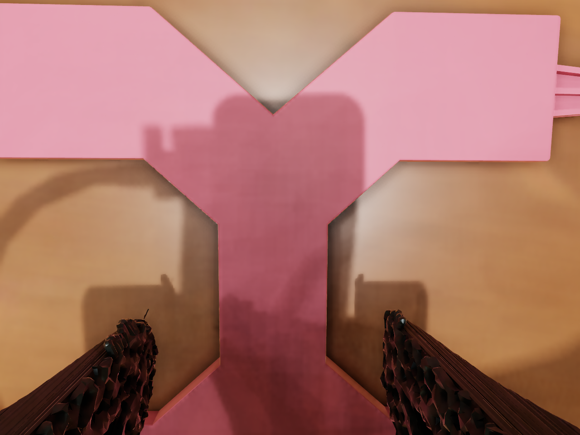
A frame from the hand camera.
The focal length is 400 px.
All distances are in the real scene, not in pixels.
Query: Distance from the spot at (119, 396) to the spot at (354, 164)? Roughly is fine. Reply in plain English.
Result: Somewhere around 8 cm.
Query: Find the distance between the spot at (151, 374) and the spot at (122, 110). Roughly is fine. Reply in plain English.
Result: Roughly 7 cm.
Query: In the actual world, the spot at (102, 121) is how far from the spot at (378, 257)? Roughly is fine. Reply in plain English.
Result: Estimated: 9 cm.
Query: How far does the camera sit from the spot at (151, 374)? Roughly is fine. Reply in plain English.
Result: Its depth is about 10 cm.
Query: Give me the depth of the spot at (354, 164). Roughly is fine. Reply in plain English.
Result: The spot at (354, 164) sits about 11 cm away.
